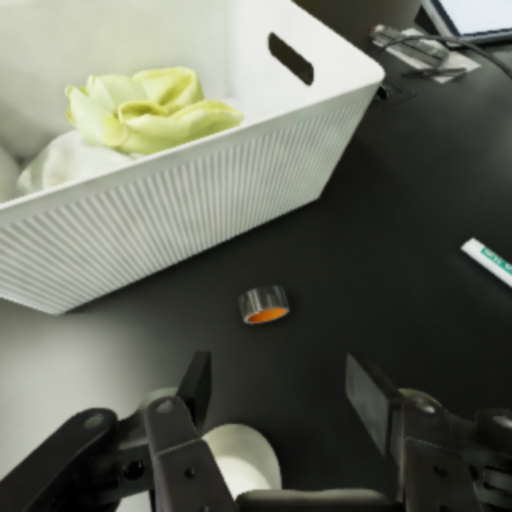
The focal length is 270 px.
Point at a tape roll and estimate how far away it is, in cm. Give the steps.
Position in the image: (258, 303)
Edges: (241, 309), (286, 298)
Apparent size = √((286 - 241)² + (309 - 298)²) = 46 px
Physical size ≈ 4.4 cm
Depth = focal length · physical size / apparent size = 270 · 4.4 / 46 = 25.8 cm
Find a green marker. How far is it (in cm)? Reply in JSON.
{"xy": [484, 260], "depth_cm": 32.5}
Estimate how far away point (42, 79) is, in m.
0.339
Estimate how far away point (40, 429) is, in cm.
24.0
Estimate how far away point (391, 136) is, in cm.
45.1
